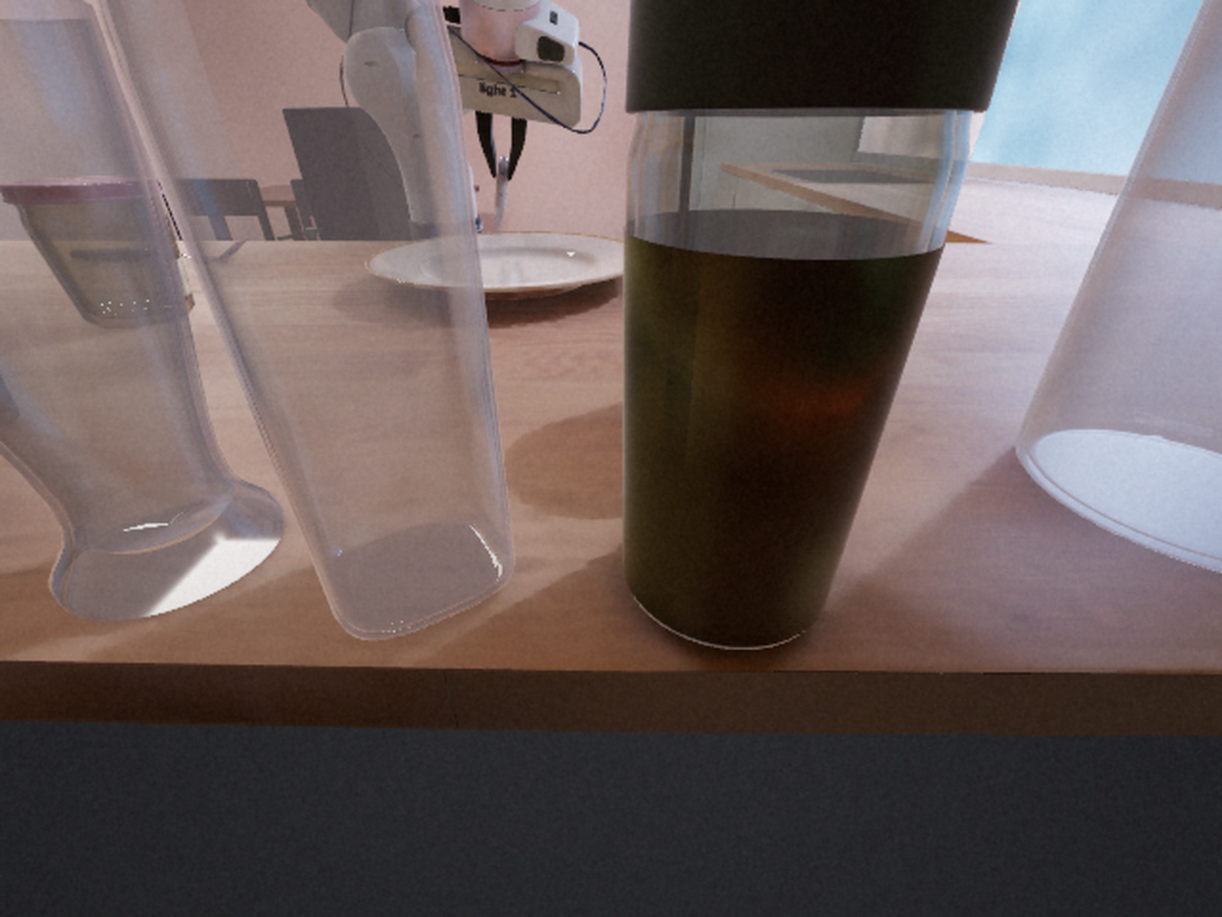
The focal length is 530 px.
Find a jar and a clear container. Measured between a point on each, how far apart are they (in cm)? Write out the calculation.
Jar: at (808, 245), depth ≈ 9.0 cm
Clear container: at (337, 377), depth ≈ 10.8 cm
Difference in the image plane ≈ 9.2 cm
Depth difference = 10.8 − 9.0 = 1.8 cm
Straight-line distance = √(difference in the image plane² + depth difference²) = √(9.2² + 1.8²) = 9.4 cm
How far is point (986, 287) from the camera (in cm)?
49.9
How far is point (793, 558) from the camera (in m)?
0.13
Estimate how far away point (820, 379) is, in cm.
10.2
